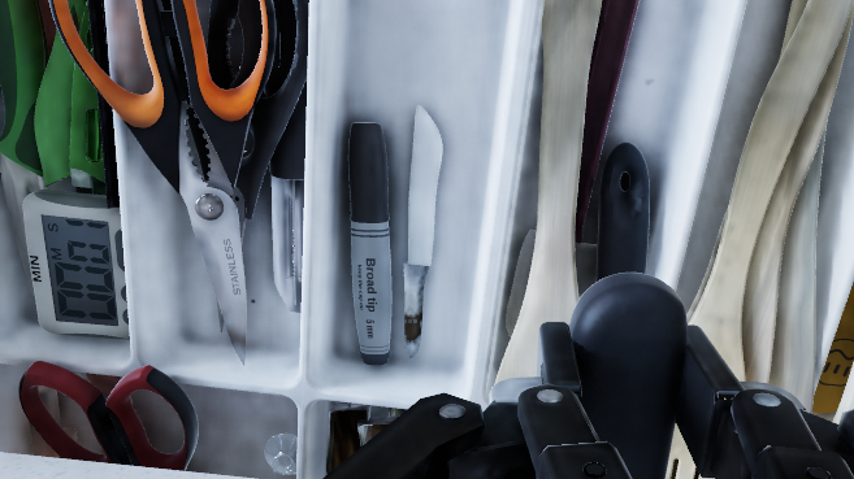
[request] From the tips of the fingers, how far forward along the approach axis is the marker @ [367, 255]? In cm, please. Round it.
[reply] 19
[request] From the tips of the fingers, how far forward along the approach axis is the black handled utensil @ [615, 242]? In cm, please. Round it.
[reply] 18
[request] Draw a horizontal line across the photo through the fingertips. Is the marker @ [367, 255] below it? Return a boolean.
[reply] false
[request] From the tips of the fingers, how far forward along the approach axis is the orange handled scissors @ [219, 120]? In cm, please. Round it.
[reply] 16
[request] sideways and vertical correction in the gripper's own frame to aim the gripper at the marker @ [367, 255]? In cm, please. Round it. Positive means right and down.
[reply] (-11, 3)
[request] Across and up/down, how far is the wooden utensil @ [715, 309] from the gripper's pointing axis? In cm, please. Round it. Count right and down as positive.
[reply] (8, 5)
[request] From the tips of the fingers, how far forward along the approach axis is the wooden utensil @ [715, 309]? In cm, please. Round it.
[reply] 17
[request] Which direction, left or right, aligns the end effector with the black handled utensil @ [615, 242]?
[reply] right
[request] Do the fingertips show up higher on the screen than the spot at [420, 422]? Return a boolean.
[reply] true
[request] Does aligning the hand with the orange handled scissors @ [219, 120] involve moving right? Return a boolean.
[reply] false
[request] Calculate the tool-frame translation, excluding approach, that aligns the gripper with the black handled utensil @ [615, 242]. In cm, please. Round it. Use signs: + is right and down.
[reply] (3, 2)
